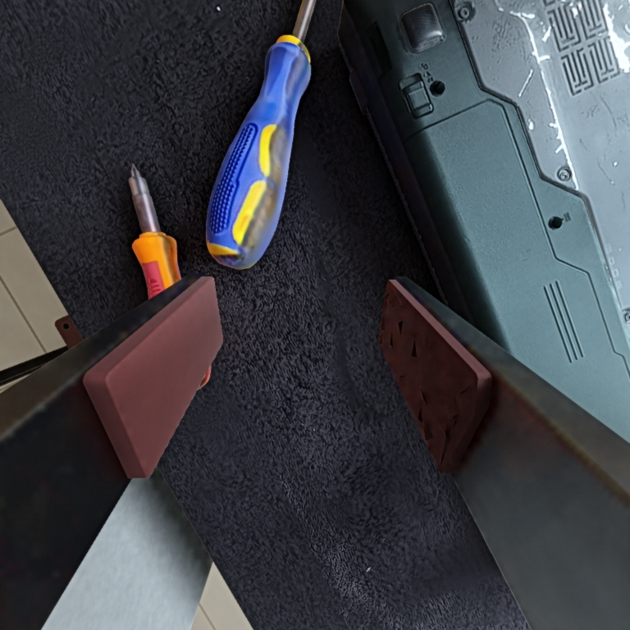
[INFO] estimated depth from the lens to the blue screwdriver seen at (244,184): 10.5 cm
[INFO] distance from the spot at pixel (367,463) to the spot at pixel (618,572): 15.0 cm
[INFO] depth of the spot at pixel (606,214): 11.6 cm
